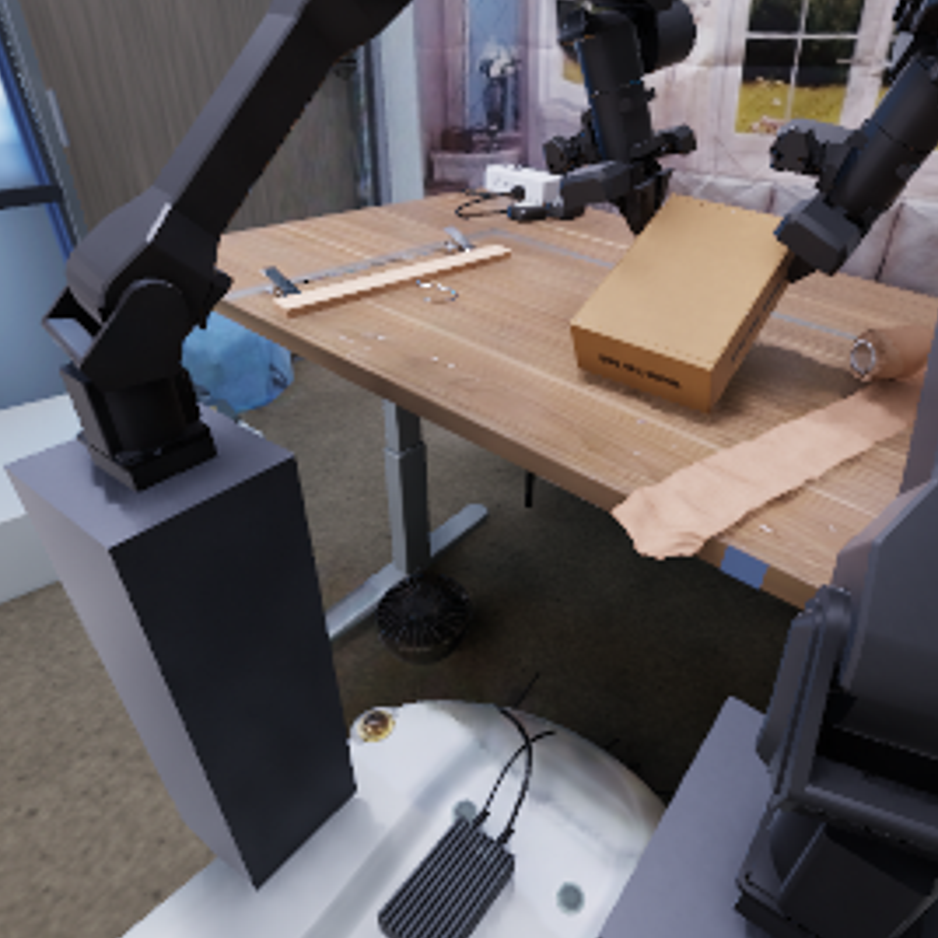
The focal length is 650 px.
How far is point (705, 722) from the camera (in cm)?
132.7
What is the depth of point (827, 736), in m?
0.236
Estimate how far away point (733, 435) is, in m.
0.577
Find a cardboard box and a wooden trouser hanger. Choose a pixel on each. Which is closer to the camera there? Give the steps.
Cardboard box: pixel (673, 278), depth: about 62.2 cm
Wooden trouser hanger: pixel (474, 257), depth: about 88.4 cm
Depths: 62.2 < 88.4
Closer to the camera: cardboard box
